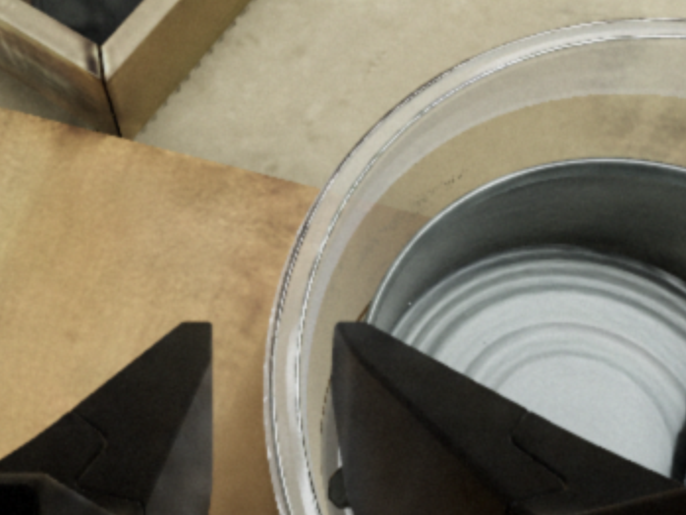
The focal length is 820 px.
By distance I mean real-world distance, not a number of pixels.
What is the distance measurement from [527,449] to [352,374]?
0.03m

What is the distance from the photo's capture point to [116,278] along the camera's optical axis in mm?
182

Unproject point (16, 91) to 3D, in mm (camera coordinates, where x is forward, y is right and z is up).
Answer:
(220, -92, 47)

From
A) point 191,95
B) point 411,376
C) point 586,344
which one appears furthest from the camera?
point 191,95

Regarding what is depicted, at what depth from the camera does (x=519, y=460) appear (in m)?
0.07

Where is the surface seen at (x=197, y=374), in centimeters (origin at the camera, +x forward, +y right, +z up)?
(8.4, -1.5, -1.2)

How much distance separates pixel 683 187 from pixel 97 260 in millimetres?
119

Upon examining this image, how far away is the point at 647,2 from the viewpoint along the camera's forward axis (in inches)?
9.68

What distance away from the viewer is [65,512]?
0.04 meters

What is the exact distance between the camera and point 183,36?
0.680ft

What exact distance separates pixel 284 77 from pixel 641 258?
0.10m

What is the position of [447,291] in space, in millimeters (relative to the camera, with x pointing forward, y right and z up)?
(177, 21, -7)

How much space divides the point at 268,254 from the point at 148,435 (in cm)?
12.0

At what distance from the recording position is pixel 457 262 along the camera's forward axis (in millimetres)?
175

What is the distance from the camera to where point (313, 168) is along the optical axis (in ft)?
0.72

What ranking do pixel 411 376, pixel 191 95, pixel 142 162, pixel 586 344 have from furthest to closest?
pixel 191 95 → pixel 142 162 → pixel 586 344 → pixel 411 376

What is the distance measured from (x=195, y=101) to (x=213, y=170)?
0.04m

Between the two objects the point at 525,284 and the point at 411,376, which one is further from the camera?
the point at 525,284

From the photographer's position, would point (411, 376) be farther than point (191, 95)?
No

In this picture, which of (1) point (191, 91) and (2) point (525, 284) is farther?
(1) point (191, 91)

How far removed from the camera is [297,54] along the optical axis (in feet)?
0.76

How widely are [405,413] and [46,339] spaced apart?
120 millimetres

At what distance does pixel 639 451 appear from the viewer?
16.5cm
